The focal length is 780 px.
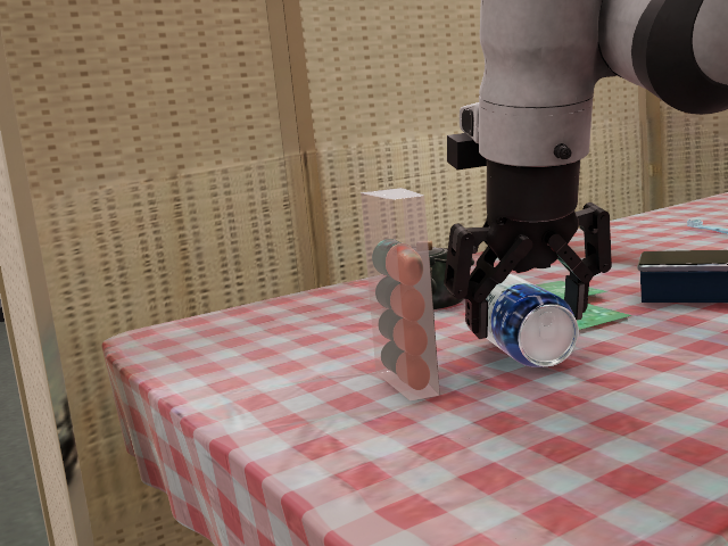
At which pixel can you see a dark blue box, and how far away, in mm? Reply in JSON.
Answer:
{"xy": [681, 284], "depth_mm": 831}

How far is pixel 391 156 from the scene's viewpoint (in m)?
1.47

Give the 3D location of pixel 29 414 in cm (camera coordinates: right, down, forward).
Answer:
(-49.8, 21.0, 116.1)

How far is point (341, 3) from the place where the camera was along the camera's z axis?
1366mm

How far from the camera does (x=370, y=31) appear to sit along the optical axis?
4.610 ft

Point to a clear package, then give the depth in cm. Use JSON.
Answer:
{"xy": [406, 314], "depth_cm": 61.7}

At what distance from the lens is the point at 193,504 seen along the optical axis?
0.71 metres

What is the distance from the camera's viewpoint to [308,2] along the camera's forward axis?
1329mm

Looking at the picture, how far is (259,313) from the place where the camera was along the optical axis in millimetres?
968

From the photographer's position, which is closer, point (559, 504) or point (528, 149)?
point (559, 504)

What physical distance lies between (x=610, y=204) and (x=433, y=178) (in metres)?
0.57

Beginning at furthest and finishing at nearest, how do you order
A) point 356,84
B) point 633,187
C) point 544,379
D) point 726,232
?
1. point 633,187
2. point 356,84
3. point 726,232
4. point 544,379

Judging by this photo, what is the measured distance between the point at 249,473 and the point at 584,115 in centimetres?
36.1

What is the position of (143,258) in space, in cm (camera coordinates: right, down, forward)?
(-35.1, -2.3, 124.6)

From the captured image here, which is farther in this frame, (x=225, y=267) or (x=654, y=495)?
(x=225, y=267)

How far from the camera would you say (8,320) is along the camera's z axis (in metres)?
1.13

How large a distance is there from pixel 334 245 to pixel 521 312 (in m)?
0.79

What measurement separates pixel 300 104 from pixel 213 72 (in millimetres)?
161

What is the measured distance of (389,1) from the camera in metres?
1.42
